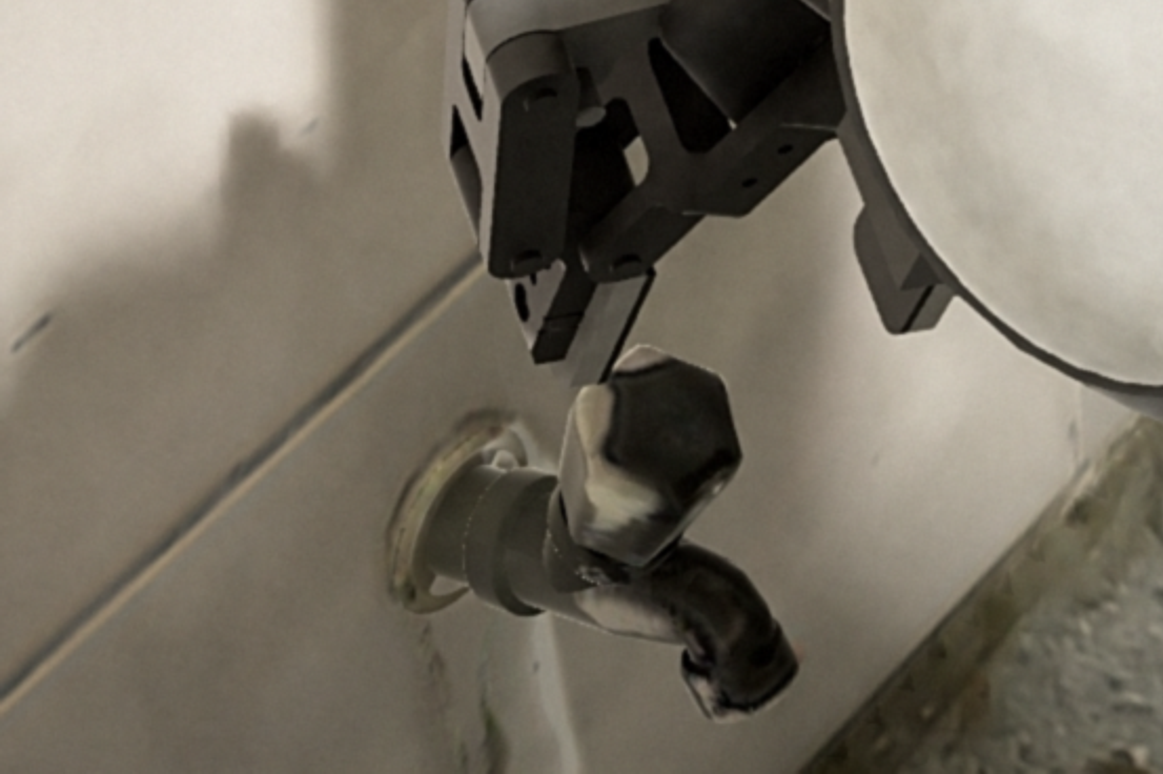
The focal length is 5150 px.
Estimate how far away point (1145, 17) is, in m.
0.51
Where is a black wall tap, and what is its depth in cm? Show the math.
Location: (484, 505)
Edges: (412, 503), (788, 639)
Span in the image = √((788 − 412)² + (639 − 503)²) = 400 px
Actual span ≈ 7.4 cm
Depth = focal length × actual span ÷ span in the image = 5150 × 7.4 ÷ 400 = 95.3 cm
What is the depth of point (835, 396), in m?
1.04
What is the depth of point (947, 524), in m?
1.10
